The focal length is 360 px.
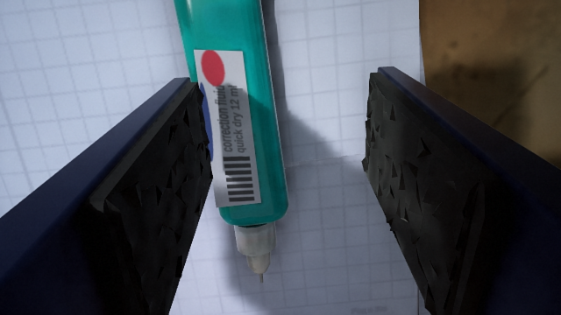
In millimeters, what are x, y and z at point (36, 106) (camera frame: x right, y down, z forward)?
(-78, -16, 116)

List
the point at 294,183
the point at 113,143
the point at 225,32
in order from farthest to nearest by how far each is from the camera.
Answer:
the point at 294,183 > the point at 225,32 > the point at 113,143

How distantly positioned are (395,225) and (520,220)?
0.108ft

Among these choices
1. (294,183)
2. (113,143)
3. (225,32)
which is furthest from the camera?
(294,183)

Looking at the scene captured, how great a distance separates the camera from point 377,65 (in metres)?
0.112

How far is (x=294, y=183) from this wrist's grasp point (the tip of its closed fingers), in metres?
0.041

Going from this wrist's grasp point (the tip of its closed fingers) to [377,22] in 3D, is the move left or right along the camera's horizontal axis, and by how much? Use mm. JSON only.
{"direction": "right", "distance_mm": 27}

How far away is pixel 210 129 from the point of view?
10.4cm

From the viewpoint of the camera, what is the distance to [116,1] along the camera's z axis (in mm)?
106

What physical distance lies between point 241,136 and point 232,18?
0.104 feet

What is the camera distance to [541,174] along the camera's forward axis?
0.118ft

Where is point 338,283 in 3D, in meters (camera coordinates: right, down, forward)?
(0.022, 0.048, 0.138)

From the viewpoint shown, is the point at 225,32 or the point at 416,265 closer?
the point at 416,265

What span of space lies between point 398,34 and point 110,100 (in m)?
0.091

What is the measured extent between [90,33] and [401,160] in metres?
0.099

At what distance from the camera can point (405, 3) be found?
10.6 centimetres

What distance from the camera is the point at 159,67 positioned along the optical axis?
0.367ft

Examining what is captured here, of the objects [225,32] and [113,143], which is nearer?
[113,143]

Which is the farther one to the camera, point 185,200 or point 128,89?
point 128,89

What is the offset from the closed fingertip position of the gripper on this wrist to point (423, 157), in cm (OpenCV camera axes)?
(1.9, 0.7, -3.5)

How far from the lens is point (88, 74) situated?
11.3cm

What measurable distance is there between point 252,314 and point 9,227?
0.124 meters

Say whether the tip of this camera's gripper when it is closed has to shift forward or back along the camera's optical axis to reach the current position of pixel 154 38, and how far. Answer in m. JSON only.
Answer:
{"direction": "forward", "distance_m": 0.022}

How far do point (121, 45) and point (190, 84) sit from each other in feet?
0.150

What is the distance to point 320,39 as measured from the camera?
10.9cm

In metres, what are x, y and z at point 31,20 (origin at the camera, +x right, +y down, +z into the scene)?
(-0.074, -0.041, 0.108)

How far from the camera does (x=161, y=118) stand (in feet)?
0.195
